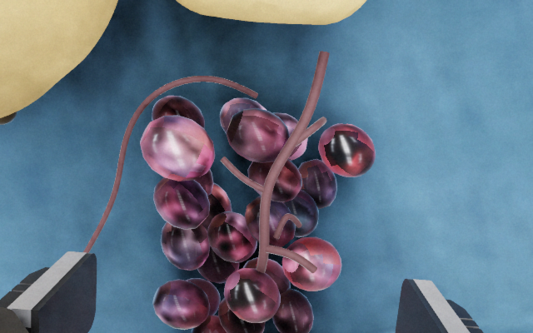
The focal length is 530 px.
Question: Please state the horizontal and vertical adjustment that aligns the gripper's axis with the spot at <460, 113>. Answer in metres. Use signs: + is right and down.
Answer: +0.078, -0.046

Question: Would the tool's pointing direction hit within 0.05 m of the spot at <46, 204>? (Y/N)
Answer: N

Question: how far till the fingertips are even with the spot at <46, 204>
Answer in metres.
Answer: 0.057

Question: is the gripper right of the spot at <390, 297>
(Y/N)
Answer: N

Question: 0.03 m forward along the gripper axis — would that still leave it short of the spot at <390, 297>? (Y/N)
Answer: Y

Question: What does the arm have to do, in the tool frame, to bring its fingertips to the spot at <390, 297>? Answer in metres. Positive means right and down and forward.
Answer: +0.055, +0.029, +0.058

